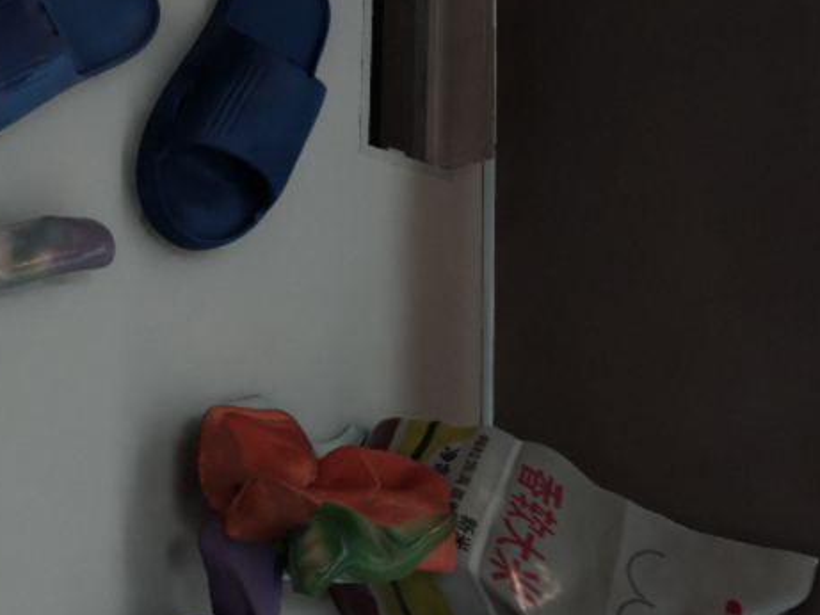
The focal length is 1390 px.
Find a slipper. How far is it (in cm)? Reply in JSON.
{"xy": [32, 47], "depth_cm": 88.1}
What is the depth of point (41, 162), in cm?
97.0
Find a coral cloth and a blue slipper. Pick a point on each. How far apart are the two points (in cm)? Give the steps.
Coral cloth: pixel (274, 496), depth ~ 90.7 cm
Blue slipper: pixel (280, 22), depth ~ 109.8 cm
Offset across the image ~ 34.6 cm
Depth offset = 109.8 - 90.7 = 19.1 cm
Distance = sqrt(offset across the image**2 + depth offset**2) = sqrt(34.6**2 + 19.1**2) = 39.5 cm
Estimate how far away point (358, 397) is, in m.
1.113
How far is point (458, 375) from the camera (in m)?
1.184
